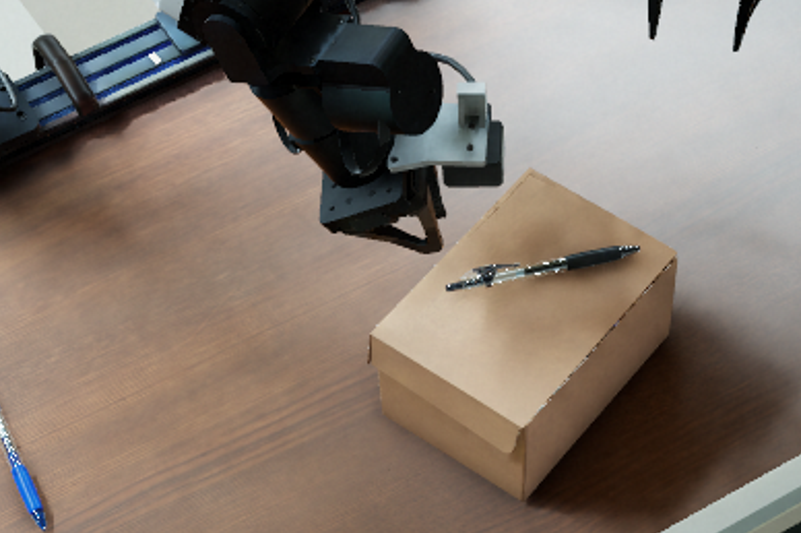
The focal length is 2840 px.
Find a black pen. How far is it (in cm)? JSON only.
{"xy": [554, 265], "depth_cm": 207.2}
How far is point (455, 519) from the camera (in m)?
2.07
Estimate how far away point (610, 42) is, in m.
2.35
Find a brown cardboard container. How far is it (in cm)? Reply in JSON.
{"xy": [500, 379], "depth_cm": 202.0}
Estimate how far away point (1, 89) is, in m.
2.28
